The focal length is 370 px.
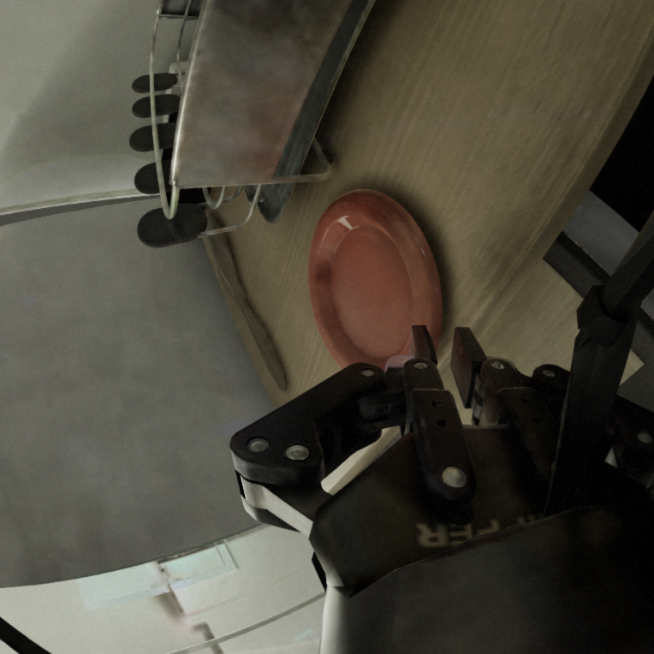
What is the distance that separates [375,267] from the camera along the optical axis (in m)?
0.231

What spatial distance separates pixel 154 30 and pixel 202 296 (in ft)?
1.360

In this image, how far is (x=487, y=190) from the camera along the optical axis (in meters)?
0.151

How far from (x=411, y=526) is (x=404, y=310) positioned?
163 mm

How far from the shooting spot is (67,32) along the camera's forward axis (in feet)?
1.308

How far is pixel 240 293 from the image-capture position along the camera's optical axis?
0.478m

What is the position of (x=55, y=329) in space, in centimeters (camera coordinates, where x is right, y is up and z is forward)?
(-43.6, -1.8, 47.6)

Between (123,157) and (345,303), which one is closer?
(345,303)

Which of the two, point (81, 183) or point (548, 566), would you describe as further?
point (81, 183)

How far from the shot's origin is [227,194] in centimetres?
47.6

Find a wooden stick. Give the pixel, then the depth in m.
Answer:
(226,260), 0.503 m

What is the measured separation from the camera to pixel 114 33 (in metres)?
0.453

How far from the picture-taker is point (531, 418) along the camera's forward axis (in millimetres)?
84

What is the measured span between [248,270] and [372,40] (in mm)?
314

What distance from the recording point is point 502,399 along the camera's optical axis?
3.78 inches

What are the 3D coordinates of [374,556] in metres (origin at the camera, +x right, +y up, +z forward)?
(0.008, -0.043, 0.058)

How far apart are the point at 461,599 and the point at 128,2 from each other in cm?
83.3

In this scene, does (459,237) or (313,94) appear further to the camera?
(313,94)
